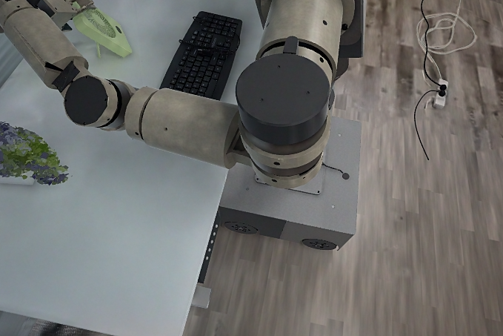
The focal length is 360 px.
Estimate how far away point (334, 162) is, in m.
1.45
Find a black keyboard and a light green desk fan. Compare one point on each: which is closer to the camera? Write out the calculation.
Black keyboard: at (215, 70), depth: about 98.0 cm
Light green desk fan: at (92, 30), depth: about 88.4 cm
Depths: 88.4 < 98.0
Closer: light green desk fan
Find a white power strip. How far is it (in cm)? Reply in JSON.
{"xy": [441, 104], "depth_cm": 202.5}
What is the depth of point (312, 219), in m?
1.31
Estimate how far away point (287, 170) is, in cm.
46.8
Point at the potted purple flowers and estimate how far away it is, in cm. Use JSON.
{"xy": [21, 162], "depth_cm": 69.6}
